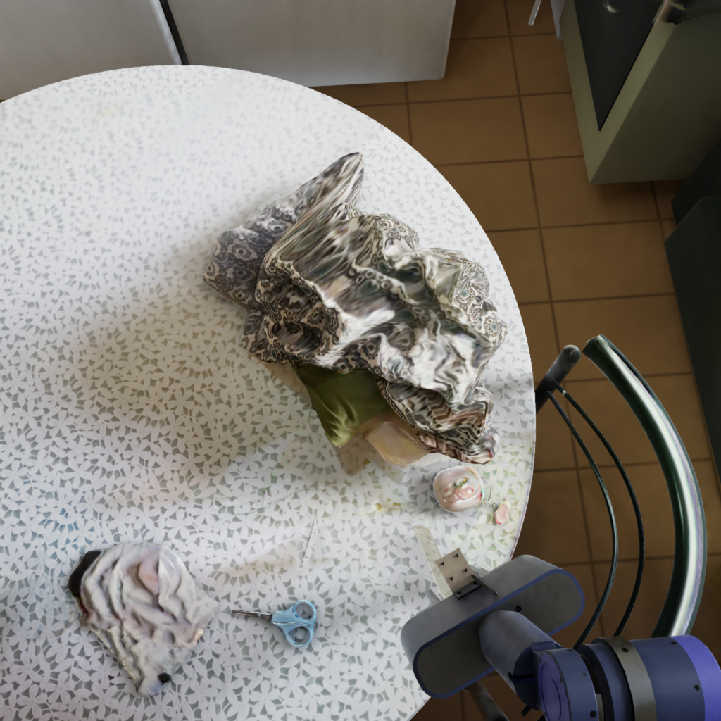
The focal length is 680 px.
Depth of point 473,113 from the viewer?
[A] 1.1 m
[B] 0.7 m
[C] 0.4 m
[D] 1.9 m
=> [D] 1.9 m
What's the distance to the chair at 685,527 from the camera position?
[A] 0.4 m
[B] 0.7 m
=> [B] 0.7 m
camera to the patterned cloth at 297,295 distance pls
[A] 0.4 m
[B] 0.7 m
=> [B] 0.7 m
